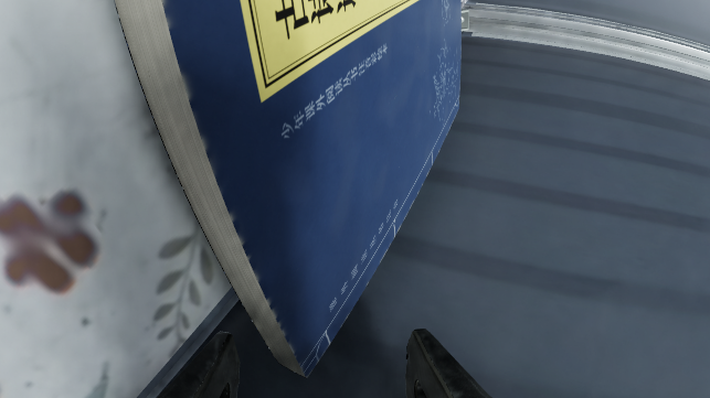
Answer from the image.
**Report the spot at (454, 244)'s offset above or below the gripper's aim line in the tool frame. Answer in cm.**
down: 1.5

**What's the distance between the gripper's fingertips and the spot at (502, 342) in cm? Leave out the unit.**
7.7

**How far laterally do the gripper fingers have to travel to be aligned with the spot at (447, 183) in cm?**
right: 7.3

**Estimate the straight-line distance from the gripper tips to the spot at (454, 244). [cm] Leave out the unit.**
9.5

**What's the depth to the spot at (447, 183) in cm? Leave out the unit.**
19.2

